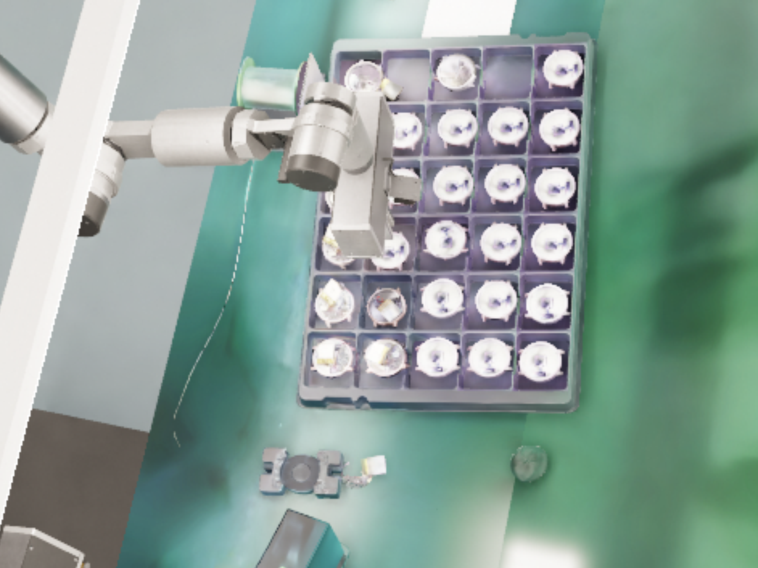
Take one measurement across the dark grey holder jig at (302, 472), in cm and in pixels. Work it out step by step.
Actual size ≈ 7.8 cm
Edge pixels: (265, 470), (336, 474)
Size in the image = √((336 - 265)² + (474 - 470)²) = 71 px
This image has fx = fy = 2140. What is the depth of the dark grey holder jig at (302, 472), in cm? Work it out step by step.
Distance from the camera = focal length × actual size / size in the image = 2140 × 7.8 / 71 = 235.1 cm
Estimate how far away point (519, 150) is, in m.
2.428
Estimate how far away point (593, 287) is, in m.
2.350
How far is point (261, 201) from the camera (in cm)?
248.8
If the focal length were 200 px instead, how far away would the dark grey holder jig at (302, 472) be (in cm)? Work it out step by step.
Distance from the camera = focal length × actual size / size in the image = 200 × 7.8 / 71 = 22.0 cm
